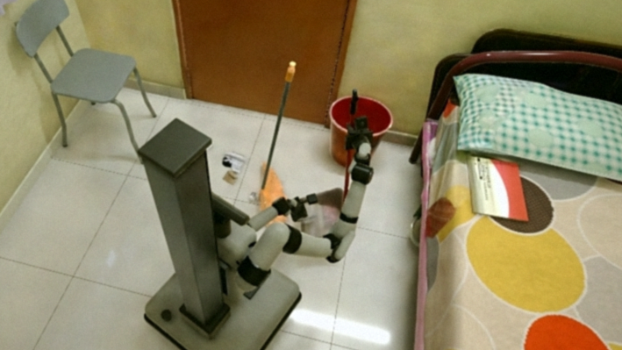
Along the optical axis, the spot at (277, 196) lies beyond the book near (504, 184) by 0.57 m.
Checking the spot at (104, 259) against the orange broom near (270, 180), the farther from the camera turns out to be the orange broom near (270, 180).
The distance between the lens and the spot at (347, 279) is 2.18 m.
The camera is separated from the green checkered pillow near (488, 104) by 1.92 m.
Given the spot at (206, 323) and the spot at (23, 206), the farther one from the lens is the spot at (23, 206).
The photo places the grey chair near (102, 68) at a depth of 2.22 m.
